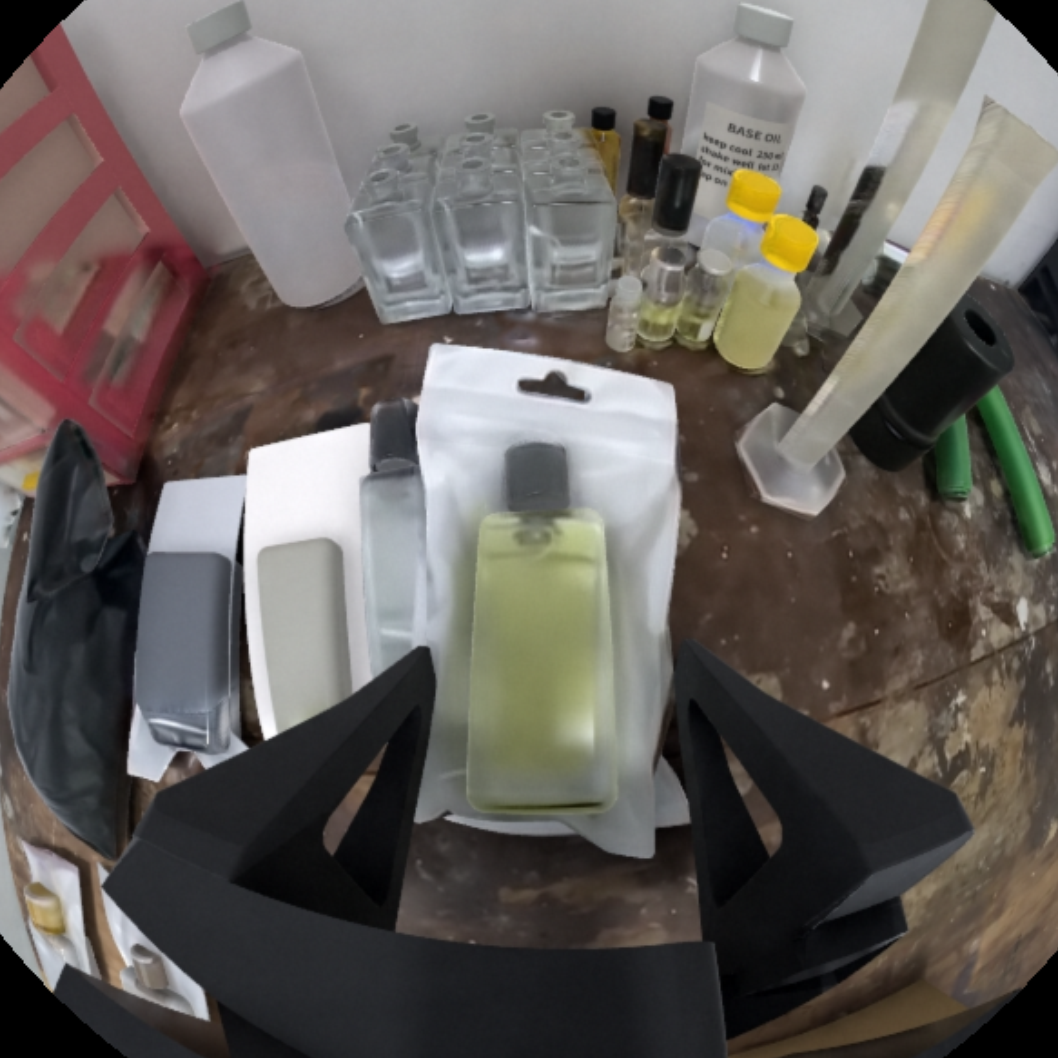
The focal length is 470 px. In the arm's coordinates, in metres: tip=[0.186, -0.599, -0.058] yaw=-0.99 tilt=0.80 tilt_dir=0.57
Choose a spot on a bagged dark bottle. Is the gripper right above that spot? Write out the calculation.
Bagged dark bottle: pixel (178, 597)
Where the gripper would land: (554, 665)
Offset right in the picture ≈ -0.142 m
Offset up in the picture ≈ 0.011 m
Picture right, in the arm's axes = (cos(yaw), sin(yaw)) = (cos(-0.99), sin(-0.99)) = (0.549, -0.836)
Picture up, in the arm's axes = (-sin(yaw), cos(yaw)) = (0.836, 0.549)
Move = offset right × picture right + offset up × picture up = -0.142 × (0.549, -0.836) + 0.011 × (0.836, 0.549) = (-0.069, 0.125) m
New position = tip + move = (0.186, -0.599) + (-0.069, 0.125) = (0.117, -0.474) m
Length of the move = √((-0.069)² + 0.125²) = 0.143 m
Lined up (within 0.02 m)? 0.143 ≥ 0.02, so no
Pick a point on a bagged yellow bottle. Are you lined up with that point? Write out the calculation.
Bagged yellow bottle: pixel (570, 623)
Where the gripper would land: (554, 665)
Offset right in the picture ≈ 0.004 m
Offset up in the picture ≈ 0.009 m
Picture right, in the arm's axes = (cos(yaw), sin(yaw)) = (cos(-0.99), sin(-0.99)) = (0.549, -0.836)
Picture up, in the arm's axes = (-sin(yaw), cos(yaw)) = (0.836, 0.549)
Move = offset right × picture right + offset up × picture up = 0.004 × (0.549, -0.836) + 0.009 × (0.836, 0.549) = (0.010, 0.002) m
New position = tip + move = (0.186, -0.599) + (0.010, 0.002) = (0.196, -0.597) m
Length of the move = √(0.010² + 0.002²) = 0.010 m
Lined up (within 0.02 m)? 0.010 < 0.02, so yes
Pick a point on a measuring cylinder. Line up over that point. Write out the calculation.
Measuring cylinder: pixel (821, 305)
Where the gripper would land: (554, 665)
Offset right in the picture ≈ 0.140 m
Offset up in the picture ≈ 0.170 m
Picture right, in the arm's axes = (cos(yaw), sin(yaw)) = (cos(-0.99), sin(-0.99)) = (0.549, -0.836)
Picture up, in the arm's axes = (-sin(yaw), cos(yaw)) = (0.836, 0.549)
Move = offset right × picture right + offset up × picture up = 0.140 × (0.549, -0.836) + 0.170 × (0.836, 0.549) = (0.219, -0.024) m
New position = tip + move = (0.186, -0.599) + (0.219, -0.024) = (0.405, -0.623) m
Length of the move = √(0.219² + (-0.024)²) = 0.220 m
Lined up to begin with (within 0.02 m)? 0.220 ≥ 0.02, so no
